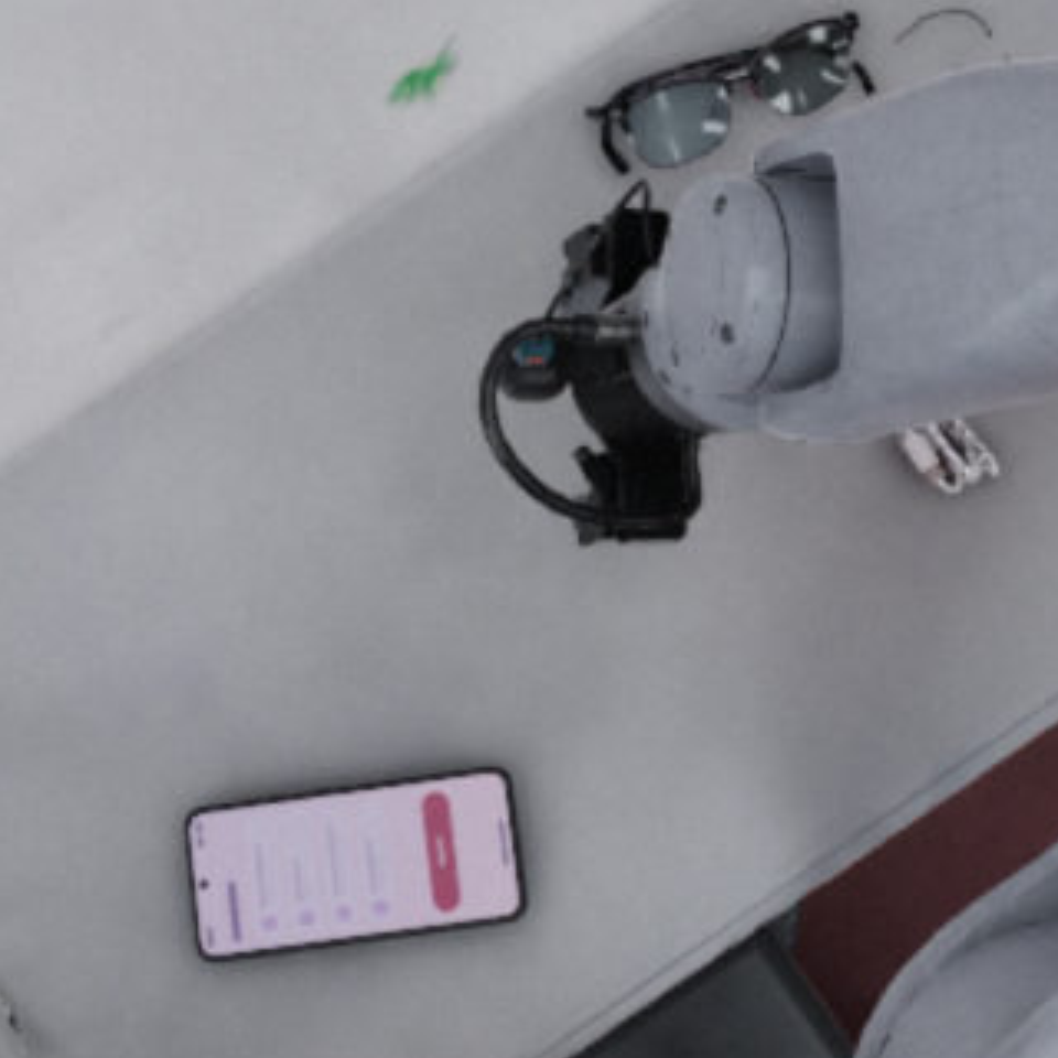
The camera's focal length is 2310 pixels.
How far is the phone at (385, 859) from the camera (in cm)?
109.6
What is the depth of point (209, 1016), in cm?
109.0
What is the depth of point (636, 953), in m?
1.080
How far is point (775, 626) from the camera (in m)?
1.099
